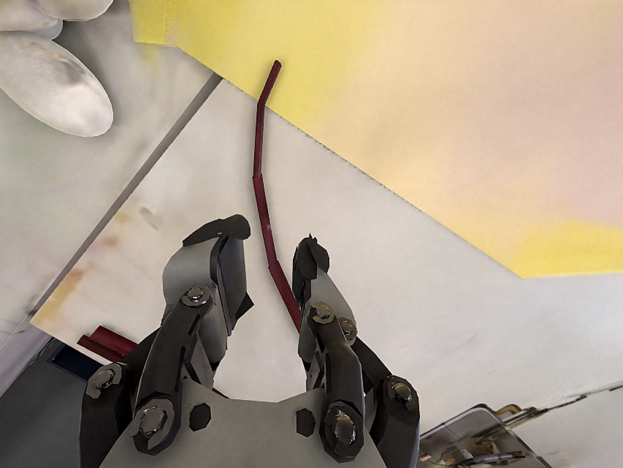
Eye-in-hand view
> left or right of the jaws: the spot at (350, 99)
Right.
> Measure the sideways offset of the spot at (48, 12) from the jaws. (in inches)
Left by 5.8 in.
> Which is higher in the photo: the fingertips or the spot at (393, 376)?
The fingertips.
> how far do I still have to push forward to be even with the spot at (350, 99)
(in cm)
11.6 cm.
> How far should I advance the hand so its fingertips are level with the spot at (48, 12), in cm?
10.1 cm.
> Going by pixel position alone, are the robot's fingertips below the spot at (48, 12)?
Yes.
